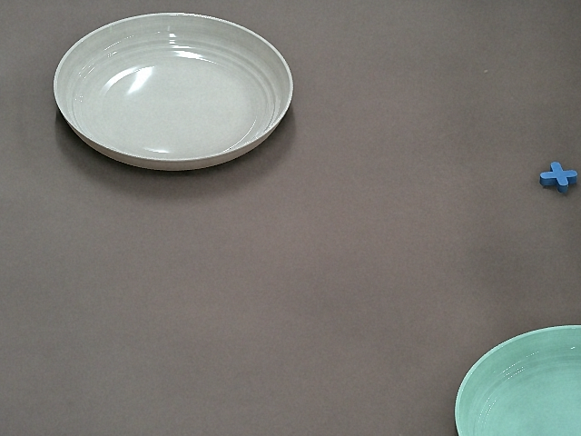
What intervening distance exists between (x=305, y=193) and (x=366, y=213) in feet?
0.177

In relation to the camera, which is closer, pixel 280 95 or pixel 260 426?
pixel 260 426

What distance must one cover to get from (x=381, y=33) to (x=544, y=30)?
5.60 inches

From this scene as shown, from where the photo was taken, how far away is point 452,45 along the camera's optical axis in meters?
2.367

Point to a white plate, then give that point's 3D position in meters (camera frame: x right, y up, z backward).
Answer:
(136, 73), at (-0.130, 0.123, -2.321)

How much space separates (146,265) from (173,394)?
14.6cm

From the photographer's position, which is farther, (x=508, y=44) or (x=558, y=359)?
(x=508, y=44)

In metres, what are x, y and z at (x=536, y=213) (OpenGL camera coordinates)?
(0.197, 0.004, -2.201)

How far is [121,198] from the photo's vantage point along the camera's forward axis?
86.75 inches

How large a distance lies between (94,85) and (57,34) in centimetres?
8.5

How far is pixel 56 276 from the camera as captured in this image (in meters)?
2.131

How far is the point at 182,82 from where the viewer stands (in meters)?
2.310

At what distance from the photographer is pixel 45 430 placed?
2003 mm

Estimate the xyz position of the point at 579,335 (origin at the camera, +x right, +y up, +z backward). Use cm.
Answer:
(21.7, -8.8, -205.5)

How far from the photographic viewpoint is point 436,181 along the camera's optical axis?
222.8cm

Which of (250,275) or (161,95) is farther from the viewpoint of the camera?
(161,95)

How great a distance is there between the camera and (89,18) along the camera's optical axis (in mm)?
2386

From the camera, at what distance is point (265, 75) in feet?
7.585
